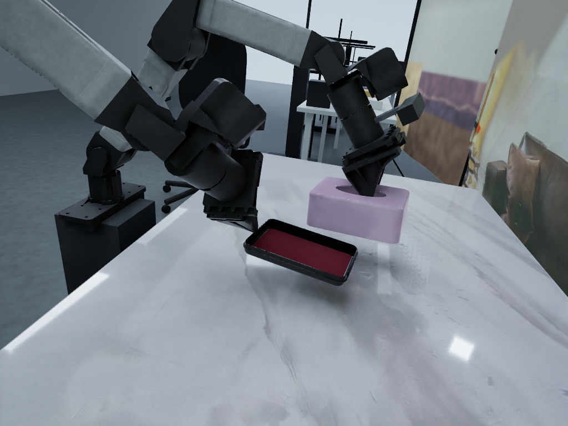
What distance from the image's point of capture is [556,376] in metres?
0.476

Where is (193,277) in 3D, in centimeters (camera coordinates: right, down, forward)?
(-14.5, 10.2, 59.4)

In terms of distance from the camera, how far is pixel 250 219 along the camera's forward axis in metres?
0.562

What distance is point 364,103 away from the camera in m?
0.605

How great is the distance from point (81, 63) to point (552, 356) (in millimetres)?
668

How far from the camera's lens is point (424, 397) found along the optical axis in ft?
1.400

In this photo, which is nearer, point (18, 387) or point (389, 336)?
point (18, 387)

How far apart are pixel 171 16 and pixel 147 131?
31.0 centimetres

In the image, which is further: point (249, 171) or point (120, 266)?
point (120, 266)

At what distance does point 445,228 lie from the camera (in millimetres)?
864

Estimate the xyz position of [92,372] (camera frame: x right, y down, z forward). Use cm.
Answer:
(-21.3, 17.8, 41.3)

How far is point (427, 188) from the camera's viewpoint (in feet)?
3.667

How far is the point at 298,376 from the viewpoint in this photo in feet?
1.429

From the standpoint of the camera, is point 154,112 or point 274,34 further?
point 274,34

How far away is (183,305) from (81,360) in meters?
0.141

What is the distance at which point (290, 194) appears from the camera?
961 millimetres

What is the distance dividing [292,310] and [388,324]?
14.0 cm
